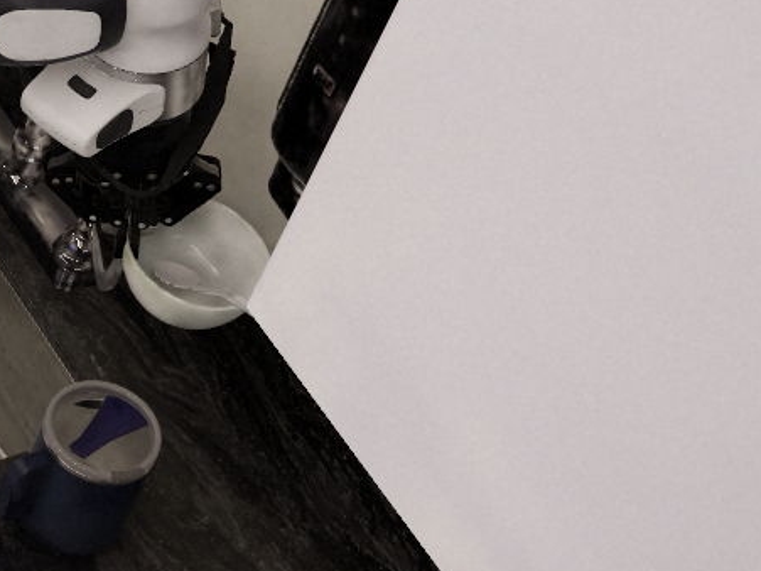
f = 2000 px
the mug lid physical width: 0.1m.
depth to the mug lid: 1.5m.
